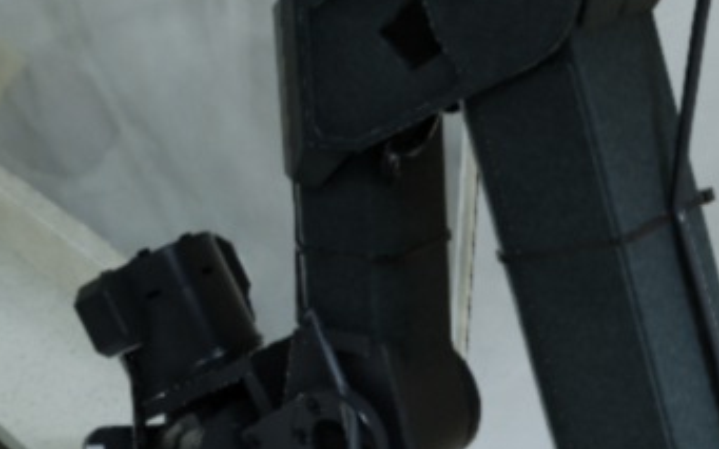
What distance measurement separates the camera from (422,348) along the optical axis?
618 mm

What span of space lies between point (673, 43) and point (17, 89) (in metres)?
0.43

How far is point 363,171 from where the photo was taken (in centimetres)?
59.0

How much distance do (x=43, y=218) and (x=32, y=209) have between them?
0.01m

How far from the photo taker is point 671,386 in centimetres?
53.2

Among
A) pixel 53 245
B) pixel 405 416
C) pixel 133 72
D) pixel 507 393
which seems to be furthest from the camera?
pixel 53 245

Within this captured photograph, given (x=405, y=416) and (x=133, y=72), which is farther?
(x=133, y=72)

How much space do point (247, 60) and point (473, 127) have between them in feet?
1.02

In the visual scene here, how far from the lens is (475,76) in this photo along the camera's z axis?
0.54 meters

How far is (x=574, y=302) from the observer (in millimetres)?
540

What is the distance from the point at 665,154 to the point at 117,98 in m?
0.47

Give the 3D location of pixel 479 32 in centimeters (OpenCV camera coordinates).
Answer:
(3.8, -6.1, 53.0)

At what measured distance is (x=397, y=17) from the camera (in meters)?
0.58

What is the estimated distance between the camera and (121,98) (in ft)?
3.12

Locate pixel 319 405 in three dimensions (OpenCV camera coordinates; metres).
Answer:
(-0.015, 0.067, 0.615)

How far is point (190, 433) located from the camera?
69.3cm

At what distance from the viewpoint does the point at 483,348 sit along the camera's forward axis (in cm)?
82.1

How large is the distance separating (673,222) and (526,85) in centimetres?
6.8

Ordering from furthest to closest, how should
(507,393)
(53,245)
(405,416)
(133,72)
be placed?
(53,245)
(133,72)
(507,393)
(405,416)

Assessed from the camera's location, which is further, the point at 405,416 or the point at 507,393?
the point at 507,393

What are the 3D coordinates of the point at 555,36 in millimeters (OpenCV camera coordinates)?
(61, -58, 514)

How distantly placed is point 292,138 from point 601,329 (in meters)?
0.14
